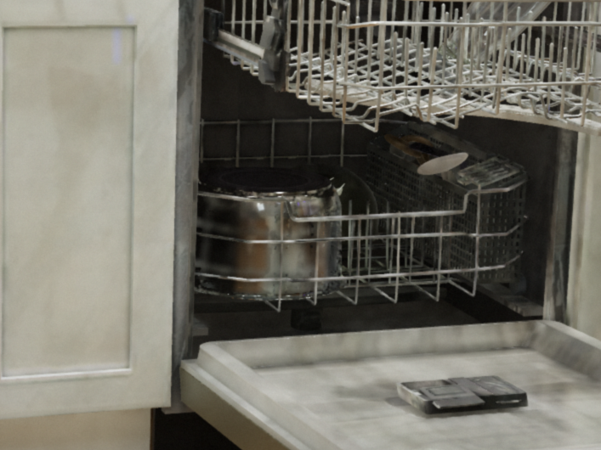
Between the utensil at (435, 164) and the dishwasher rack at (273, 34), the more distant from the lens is the utensil.
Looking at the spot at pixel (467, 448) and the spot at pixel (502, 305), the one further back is the spot at pixel (502, 305).
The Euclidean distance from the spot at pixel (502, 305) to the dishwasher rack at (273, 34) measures 0.81 m.
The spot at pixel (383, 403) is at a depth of 2.91 m.
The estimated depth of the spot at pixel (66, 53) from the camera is 2.91 m.
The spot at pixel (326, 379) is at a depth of 3.03 m.
